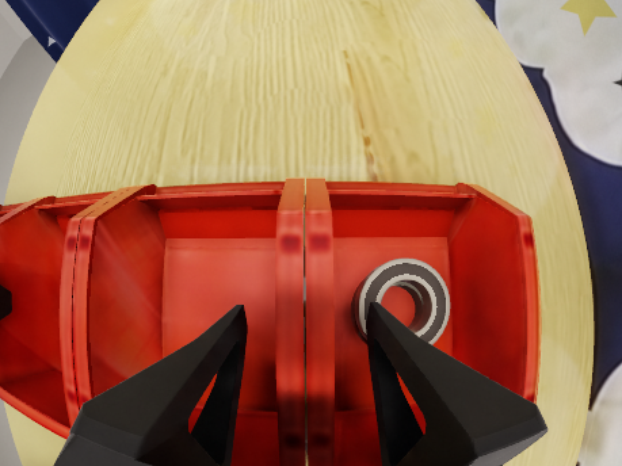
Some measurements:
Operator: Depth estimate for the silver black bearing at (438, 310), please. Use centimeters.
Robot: 14.2 centimeters
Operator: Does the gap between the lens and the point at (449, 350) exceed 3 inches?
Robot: yep
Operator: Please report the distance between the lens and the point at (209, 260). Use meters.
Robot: 0.174 meters
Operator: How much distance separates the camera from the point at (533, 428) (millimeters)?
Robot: 30 millimeters
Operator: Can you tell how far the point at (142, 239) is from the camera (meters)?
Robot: 0.148 meters
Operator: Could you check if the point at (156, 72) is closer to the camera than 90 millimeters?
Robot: nope
